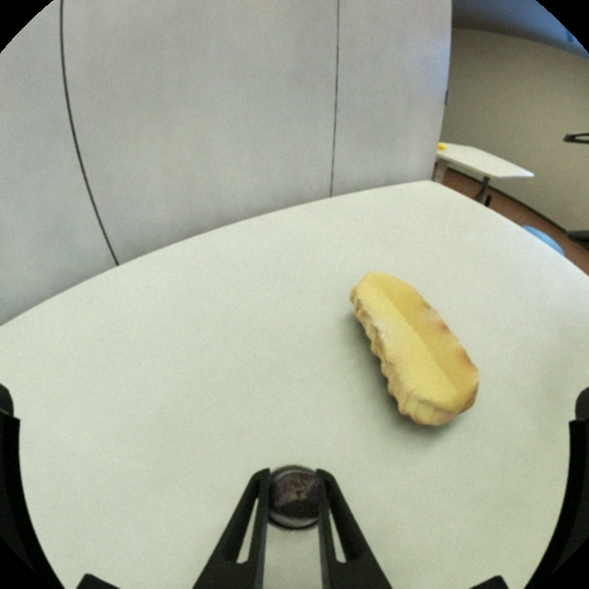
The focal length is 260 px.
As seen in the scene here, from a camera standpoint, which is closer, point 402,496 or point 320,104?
point 402,496

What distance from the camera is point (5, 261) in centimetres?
20.4

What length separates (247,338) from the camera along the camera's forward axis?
23.9 cm

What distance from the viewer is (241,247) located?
13.93 inches

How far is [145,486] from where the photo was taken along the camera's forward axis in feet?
0.43

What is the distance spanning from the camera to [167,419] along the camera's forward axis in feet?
0.58

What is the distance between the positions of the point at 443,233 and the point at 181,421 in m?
0.46

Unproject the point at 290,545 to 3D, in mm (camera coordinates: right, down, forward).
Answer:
(-3, 158, 112)

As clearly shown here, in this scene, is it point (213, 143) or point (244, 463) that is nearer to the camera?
point (244, 463)

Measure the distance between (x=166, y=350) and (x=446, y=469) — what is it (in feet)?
0.86

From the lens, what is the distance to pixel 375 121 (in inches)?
16.78

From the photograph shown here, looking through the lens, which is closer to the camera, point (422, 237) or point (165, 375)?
point (165, 375)

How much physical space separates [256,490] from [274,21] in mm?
487

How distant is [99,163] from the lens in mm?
236

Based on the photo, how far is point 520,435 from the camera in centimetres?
14.7

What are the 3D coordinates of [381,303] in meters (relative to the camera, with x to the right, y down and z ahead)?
(0.074, 0.007, 0.215)

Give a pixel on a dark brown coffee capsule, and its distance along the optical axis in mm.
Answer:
(296, 514), 77 mm

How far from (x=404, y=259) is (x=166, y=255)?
13.17 inches
